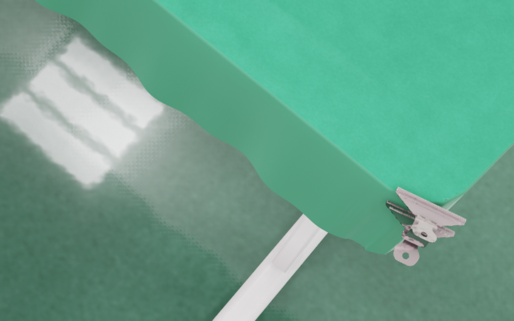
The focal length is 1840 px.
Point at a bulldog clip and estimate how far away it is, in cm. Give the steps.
Location: (424, 224)
Endpoints: (401, 262), (430, 202)
Size in the image = √((430 − 401)² + (262 − 202)²) = 67 px
Real size ≈ 7.5 cm
Depth = focal length × real size ÷ size in the image = 1840 × 7.5 ÷ 67 = 206.0 cm
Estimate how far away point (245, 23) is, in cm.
207.4
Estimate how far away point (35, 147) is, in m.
2.771
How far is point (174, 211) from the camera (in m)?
2.794
